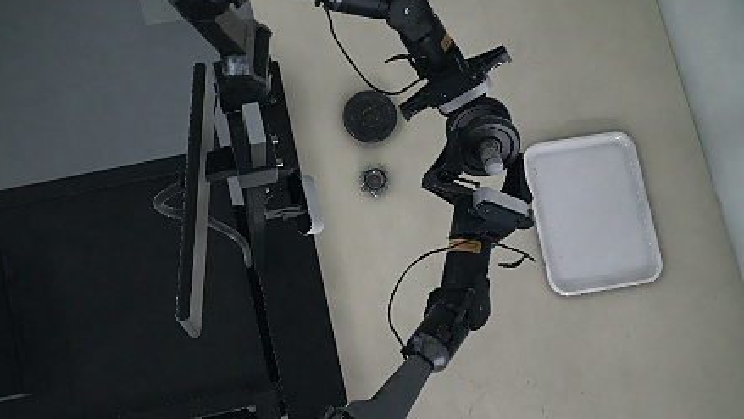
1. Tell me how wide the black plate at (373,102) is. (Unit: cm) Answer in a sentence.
I'd estimate 9 cm.
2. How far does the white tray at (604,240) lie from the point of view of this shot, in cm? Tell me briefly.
Around 165 cm.
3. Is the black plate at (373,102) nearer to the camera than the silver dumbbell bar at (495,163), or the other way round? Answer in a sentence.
The silver dumbbell bar is in front.
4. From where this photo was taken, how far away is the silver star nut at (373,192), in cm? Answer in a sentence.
It's about 164 cm away.
